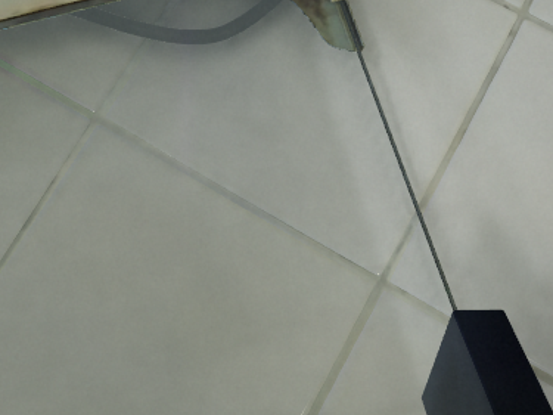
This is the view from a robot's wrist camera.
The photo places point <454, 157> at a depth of 246 millimetres.
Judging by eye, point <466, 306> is 237 millimetres from the camera.
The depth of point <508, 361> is 96 millimetres.
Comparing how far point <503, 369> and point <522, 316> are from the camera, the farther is point <522, 316>.
